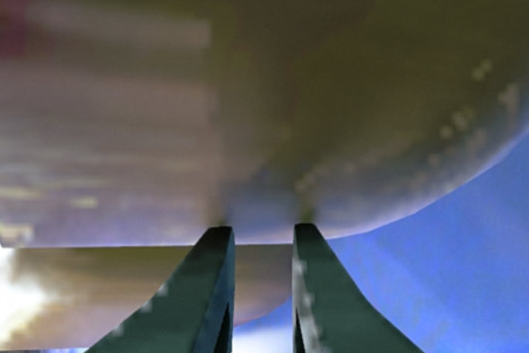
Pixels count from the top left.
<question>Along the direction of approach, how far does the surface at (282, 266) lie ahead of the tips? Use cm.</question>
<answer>Around 7.2 centimetres</answer>
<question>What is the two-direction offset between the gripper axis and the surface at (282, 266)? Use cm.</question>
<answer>0.4 centimetres right, then 7.4 centimetres down</answer>
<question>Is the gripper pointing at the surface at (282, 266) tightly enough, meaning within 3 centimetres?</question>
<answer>No</answer>
